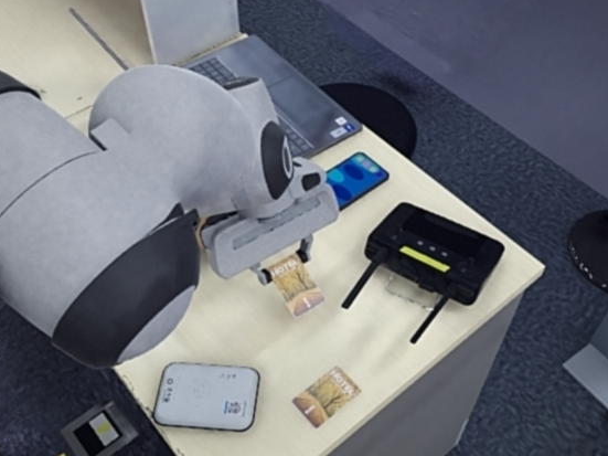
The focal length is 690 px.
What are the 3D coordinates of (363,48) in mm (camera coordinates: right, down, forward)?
(227, -685, 2627)

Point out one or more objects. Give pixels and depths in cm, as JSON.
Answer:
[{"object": "card reader", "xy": [196, 407], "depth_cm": 92.0}, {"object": "brown card", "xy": [318, 394], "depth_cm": 95.3}]

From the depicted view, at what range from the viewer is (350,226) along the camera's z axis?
1.140 metres

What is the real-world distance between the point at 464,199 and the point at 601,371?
0.650m

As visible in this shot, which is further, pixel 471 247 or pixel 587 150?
pixel 587 150

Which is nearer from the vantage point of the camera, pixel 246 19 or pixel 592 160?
pixel 592 160

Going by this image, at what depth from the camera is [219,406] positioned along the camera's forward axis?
92.1 cm

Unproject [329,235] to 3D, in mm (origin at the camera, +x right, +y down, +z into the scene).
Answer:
(41, 12, 1129)

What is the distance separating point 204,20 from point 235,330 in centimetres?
68.4

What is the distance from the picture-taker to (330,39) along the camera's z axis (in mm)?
2661

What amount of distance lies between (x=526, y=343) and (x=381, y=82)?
111.3cm

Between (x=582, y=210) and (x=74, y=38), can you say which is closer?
(x=74, y=38)

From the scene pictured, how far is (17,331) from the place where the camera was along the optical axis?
1.857 meters

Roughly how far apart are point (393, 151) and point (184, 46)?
48.5 cm

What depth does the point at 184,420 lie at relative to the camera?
35.84 inches

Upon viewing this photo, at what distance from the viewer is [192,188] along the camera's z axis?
489 millimetres

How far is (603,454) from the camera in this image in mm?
1645

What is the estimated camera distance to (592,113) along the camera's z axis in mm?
2396
